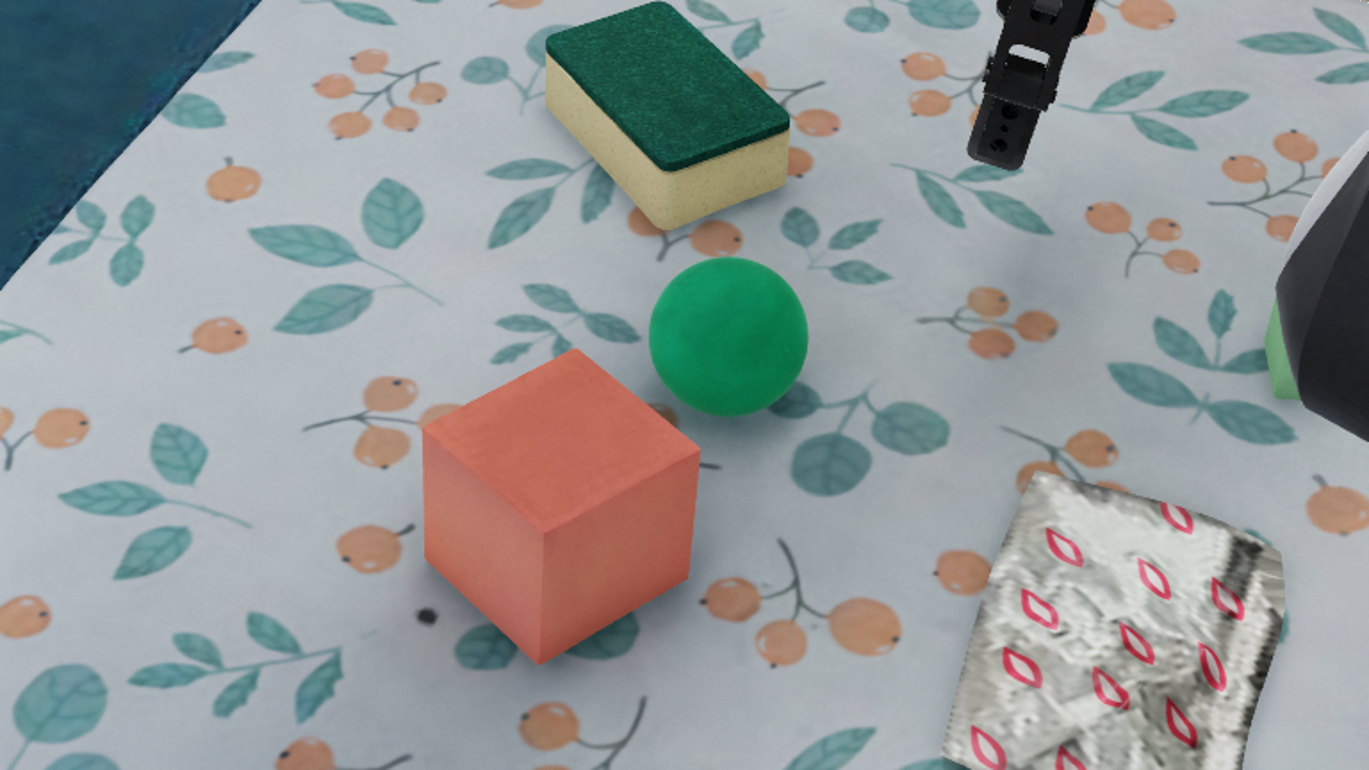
- What's the z-distance of the green ball at (701, 350) from the camera? Measure in inches. Digits only.
= 38.6
- distance from camera to the silver foil packet at (1106, 619)? Measure in inches. Digits only.
= 37.0
- The orange cube block at (585, 498) width? Measure in inches. Digits only.
= 4.2
